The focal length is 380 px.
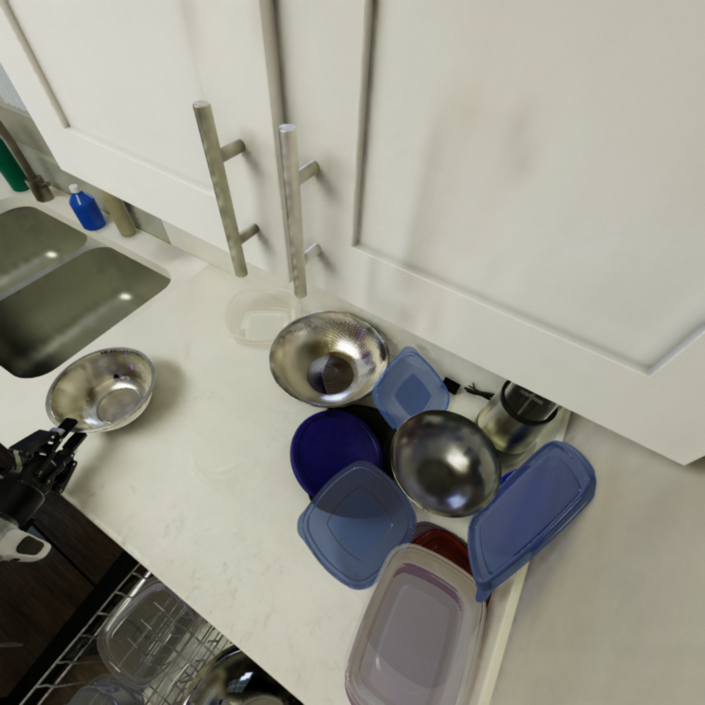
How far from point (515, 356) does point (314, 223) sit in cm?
20.7

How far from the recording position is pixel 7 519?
563 mm

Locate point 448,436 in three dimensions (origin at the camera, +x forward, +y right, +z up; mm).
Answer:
(770, 196, -172)

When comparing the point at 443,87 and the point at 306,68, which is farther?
the point at 306,68

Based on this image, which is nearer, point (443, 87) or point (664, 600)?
point (443, 87)

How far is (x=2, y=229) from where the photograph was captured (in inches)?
51.06

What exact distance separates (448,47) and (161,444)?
798mm

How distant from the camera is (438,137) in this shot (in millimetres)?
237

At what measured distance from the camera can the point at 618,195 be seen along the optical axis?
0.678 ft

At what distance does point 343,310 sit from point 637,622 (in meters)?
0.74

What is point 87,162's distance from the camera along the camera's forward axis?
17.93 inches

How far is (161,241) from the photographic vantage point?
116.1cm

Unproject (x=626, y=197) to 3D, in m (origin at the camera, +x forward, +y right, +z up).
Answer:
(0.205, 0.150, 0.084)

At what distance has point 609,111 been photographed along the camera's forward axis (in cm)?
18.5

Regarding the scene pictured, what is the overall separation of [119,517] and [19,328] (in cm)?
79.2

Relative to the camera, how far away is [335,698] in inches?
21.54

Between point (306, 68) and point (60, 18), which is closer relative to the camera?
point (306, 68)
